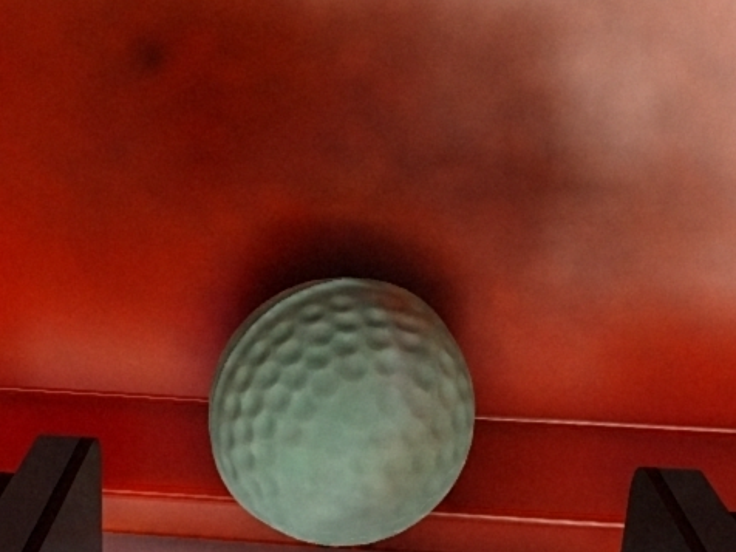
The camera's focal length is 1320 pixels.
The horizontal offset in the image from the tool tip to the spot at pixel (223, 262) is 21 millimetres left.
In the tool frame, the up-or-down offset from the tool line to the spot at pixel (223, 262) is 17 millimetres up.
Projected onto the approach axis, the distance from the fingertips to the green ball comes to 25 millimetres.
